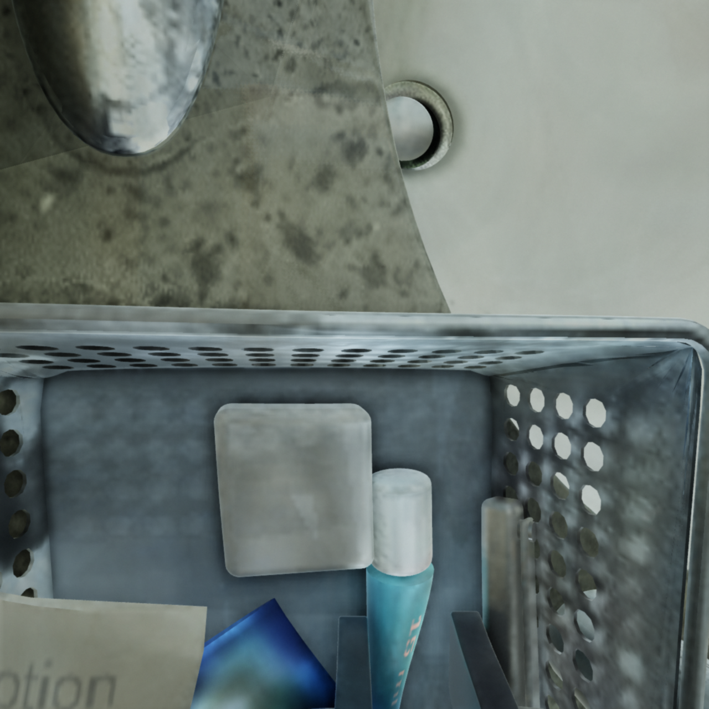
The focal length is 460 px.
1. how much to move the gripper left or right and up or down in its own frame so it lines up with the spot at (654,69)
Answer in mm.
Go 175 mm to the right and 244 mm up.
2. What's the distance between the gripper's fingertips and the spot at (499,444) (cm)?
Approximately 6.1 cm.
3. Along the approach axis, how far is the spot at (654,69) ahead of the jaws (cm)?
Around 18.8 cm forward.
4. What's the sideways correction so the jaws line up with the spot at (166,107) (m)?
0.063 m to the left, more or less.
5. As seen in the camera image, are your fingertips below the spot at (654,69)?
Yes.
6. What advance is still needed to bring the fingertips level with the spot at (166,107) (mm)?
About 10 mm along the axis.
